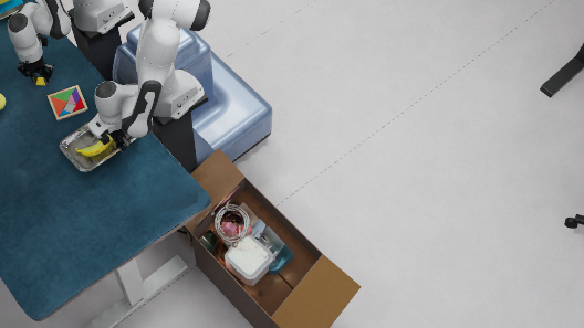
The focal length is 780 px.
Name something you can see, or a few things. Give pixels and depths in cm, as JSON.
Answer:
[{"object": "tangram board", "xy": [71, 107], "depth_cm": 288.9}]

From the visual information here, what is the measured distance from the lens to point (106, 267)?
2.587 meters

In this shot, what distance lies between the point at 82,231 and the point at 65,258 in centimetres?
11.1

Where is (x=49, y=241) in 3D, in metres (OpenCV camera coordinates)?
(-0.820, 0.261, 2.625)

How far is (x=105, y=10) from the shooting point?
3.007 metres

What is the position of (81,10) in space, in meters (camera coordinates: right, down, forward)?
(-0.800, -0.584, 2.964)

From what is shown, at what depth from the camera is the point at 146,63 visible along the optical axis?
2.335 metres

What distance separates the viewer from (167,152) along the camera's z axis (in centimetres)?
281.6

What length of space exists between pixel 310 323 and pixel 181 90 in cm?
98.2

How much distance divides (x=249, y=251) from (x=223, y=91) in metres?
0.800

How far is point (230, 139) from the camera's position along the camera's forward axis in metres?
3.386

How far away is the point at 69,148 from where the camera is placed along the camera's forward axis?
280.1 cm

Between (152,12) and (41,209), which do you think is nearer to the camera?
(152,12)

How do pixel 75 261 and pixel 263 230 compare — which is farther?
pixel 263 230

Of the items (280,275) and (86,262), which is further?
(280,275)

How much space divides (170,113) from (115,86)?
15.09 inches

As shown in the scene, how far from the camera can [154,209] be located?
8.866 ft

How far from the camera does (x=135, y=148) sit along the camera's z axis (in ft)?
9.249
